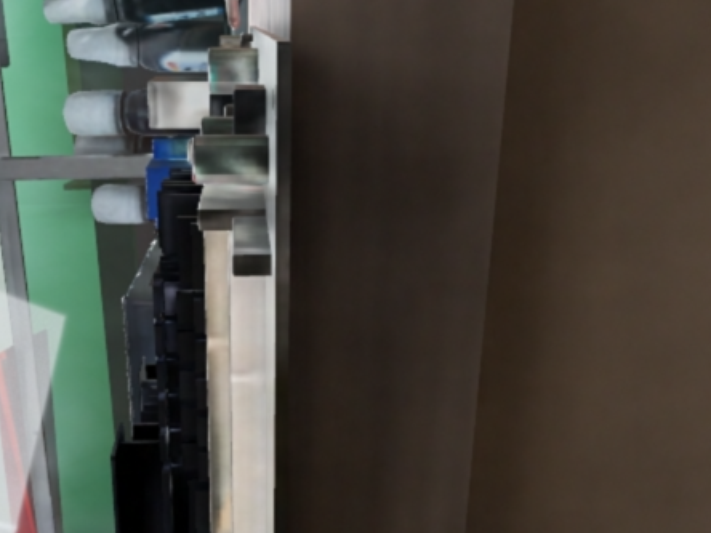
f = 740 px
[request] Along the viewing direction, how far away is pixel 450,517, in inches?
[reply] 5.1in
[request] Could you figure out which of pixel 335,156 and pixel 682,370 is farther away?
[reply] pixel 682,370
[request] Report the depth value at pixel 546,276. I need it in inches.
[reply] 6.0in
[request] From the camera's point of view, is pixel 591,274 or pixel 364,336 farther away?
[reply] pixel 591,274
